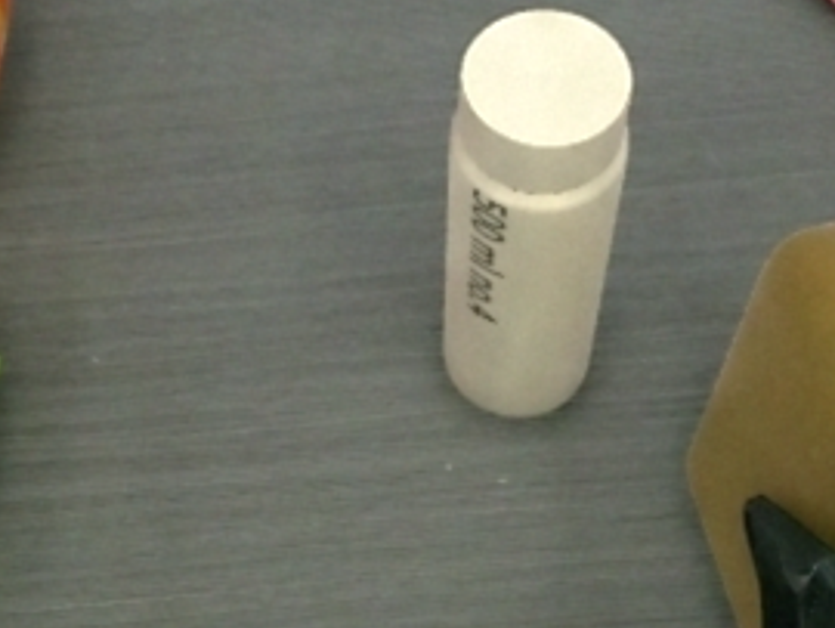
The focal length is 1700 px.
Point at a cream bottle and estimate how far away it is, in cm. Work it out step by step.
Location: (505, 348)
Endpoints: (445, 261), (605, 273)
Span in the image = √((605 − 445)² + (273 − 261)²) = 160 px
True span ≈ 5.7 cm
Depth = focal length × true span / span in the image = 1700 × 5.7 / 160 = 60.6 cm
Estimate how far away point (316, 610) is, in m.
0.649
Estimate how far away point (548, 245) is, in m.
0.568
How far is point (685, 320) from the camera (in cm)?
70.5
